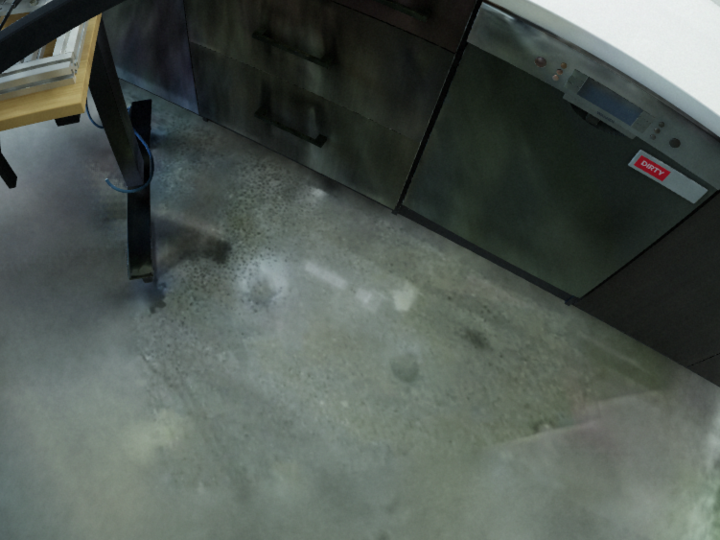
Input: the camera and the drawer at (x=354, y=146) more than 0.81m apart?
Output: Yes
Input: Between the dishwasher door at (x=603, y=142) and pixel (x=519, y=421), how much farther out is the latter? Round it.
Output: Roughly 0.4m
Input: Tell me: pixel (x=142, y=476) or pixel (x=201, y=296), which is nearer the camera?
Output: Pixel (x=142, y=476)
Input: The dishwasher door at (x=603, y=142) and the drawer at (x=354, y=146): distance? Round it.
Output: Roughly 0.7m
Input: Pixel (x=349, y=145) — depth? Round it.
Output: Roughly 1.3m
